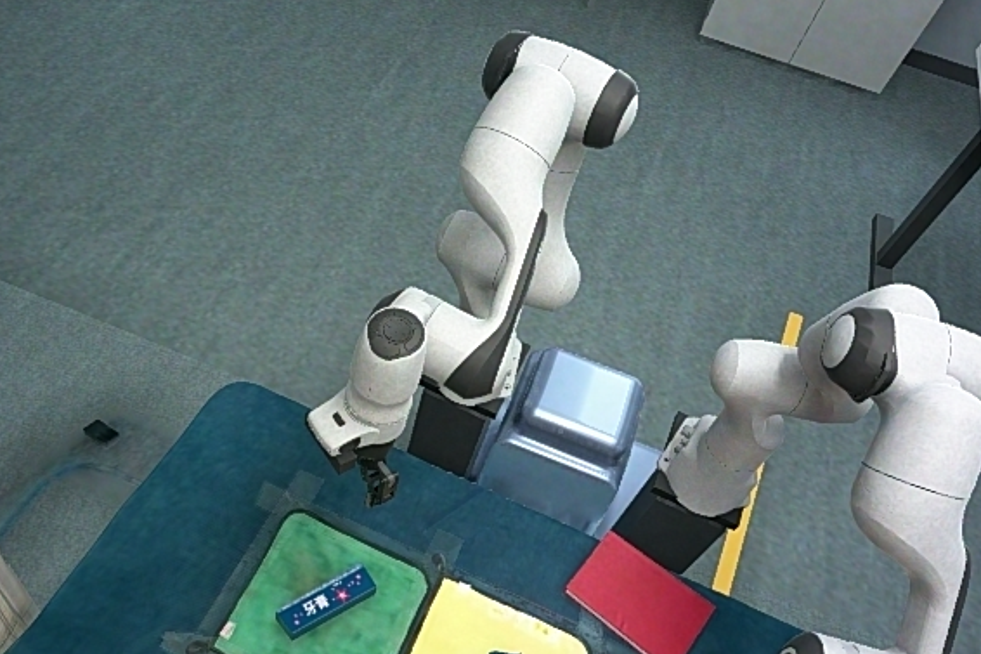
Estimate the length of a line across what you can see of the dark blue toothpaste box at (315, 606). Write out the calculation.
Actual size ≈ 16.6 cm
Edges: (280, 627), (370, 576)
Size in the image = sqrt((370 - 280)^2 + (627 - 576)^2) = 103 px
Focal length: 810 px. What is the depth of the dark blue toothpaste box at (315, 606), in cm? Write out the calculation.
Distance from the camera = focal length * actual size / size in the image = 810 * 16.6 / 103 = 130.5 cm
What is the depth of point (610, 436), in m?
1.596
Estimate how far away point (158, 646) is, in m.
1.279
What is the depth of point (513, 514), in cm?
150.0
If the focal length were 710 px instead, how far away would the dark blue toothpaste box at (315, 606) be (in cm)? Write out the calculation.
Distance from the camera = focal length * actual size / size in the image = 710 * 16.6 / 103 = 114.4 cm
